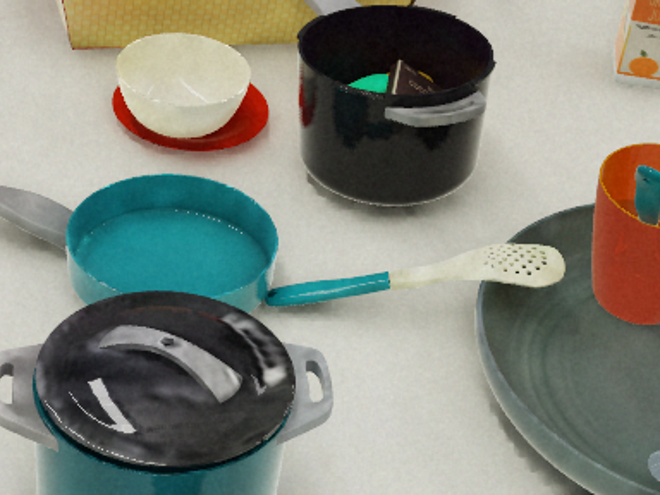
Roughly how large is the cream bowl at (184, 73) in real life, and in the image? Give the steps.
Actual span: about 7.9 cm
Edge pixels: (120, 85), (248, 85)
Span in the image = 248 - 120 = 128 px
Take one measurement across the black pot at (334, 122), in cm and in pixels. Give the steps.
Actual span: about 11.1 cm
Edge pixels: (299, 97), (484, 112)
Span in the image = sqrt((484 - 299)^2 + (112 - 97)^2) = 186 px
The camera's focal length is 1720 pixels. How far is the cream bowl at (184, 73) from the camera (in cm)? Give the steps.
Distance from the camera = focal length * actual span / span in the image = 1720 * 7.9 / 128 = 106.2 cm
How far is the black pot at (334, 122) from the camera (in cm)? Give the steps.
Distance from the camera = focal length * actual span / span in the image = 1720 * 11.1 / 186 = 102.6 cm
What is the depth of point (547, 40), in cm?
120.3
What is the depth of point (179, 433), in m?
0.718
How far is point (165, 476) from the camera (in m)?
0.712
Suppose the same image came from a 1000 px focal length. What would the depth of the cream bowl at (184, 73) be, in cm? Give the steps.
Distance from the camera = focal length * actual span / span in the image = 1000 * 7.9 / 128 = 61.7 cm
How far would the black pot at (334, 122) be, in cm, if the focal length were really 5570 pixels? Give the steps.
Distance from the camera = focal length * actual span / span in the image = 5570 * 11.1 / 186 = 332.4 cm
